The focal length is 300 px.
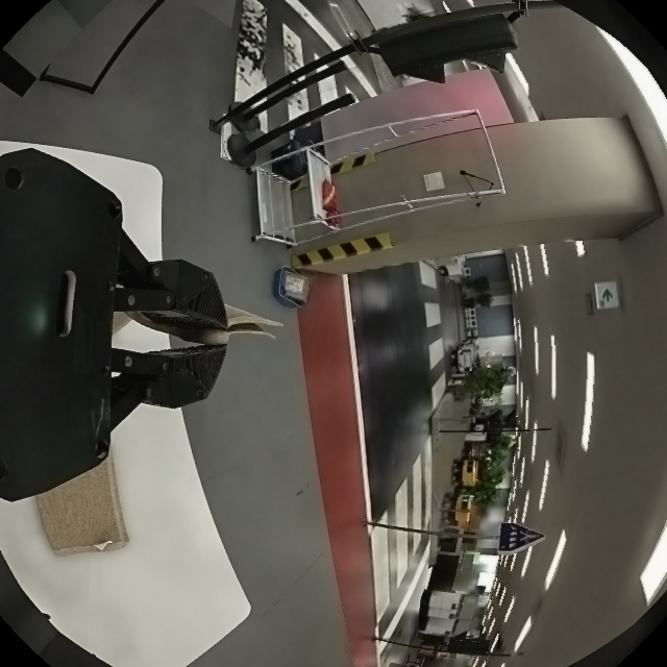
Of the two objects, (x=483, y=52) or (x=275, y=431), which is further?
(x=275, y=431)

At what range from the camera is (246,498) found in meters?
1.616

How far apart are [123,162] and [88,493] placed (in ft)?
2.059

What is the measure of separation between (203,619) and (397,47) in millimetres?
2315

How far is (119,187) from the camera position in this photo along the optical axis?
1.436 feet

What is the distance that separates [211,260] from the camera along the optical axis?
1.585 m

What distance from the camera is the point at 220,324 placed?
0.585 ft

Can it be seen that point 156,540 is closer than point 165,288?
No

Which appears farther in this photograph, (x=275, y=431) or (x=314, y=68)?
(x=275, y=431)

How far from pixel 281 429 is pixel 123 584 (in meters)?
1.667

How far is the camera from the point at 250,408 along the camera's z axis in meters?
1.764

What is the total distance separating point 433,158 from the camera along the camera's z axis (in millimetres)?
1653

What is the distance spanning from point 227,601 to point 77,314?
0.875 m

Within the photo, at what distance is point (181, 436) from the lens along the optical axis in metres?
0.543

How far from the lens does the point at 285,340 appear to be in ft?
6.961

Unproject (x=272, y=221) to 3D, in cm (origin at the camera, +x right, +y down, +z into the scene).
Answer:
(-42.1, -77.4, 195.6)

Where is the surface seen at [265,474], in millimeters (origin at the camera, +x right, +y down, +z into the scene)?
(-447, 925, 1791)
